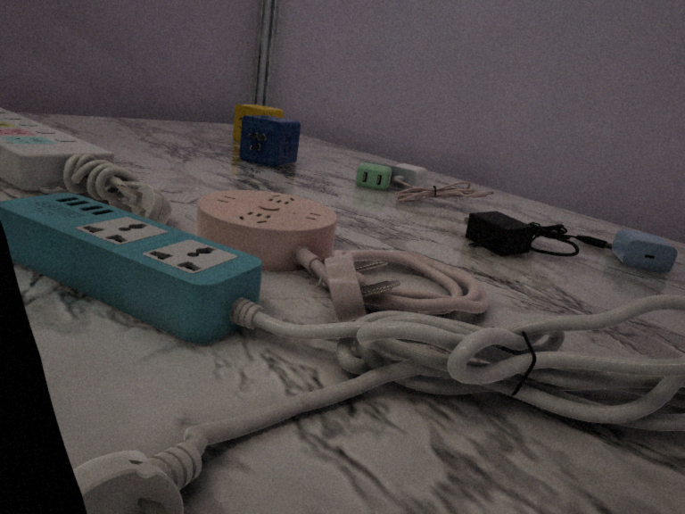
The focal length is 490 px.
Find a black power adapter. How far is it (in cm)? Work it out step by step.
Position in the image: (499, 227)
Edge pixels: (464, 219), (530, 247)
Span in pixels = sqrt((530 - 464)^2 + (247 - 219)^2) = 72 px
True span ≈ 6.8 cm
Depth = focal length * true span / span in pixels = 490 * 6.8 / 72 = 46.3 cm
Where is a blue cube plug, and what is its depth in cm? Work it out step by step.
Position in the image: (278, 151)
Edge pixels: (240, 137), (298, 144)
Span in pixels = sqrt((298 - 240)^2 + (144 - 137)^2) = 58 px
True span ≈ 8.1 cm
Depth = focal length * true span / span in pixels = 490 * 8.1 / 58 = 68.4 cm
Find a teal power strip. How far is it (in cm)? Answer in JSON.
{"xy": [203, 301], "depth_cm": 22.1}
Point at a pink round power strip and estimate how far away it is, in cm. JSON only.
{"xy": [261, 216], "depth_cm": 33.4}
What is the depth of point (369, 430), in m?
0.190
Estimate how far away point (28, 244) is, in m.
0.268
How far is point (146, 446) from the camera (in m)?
0.166
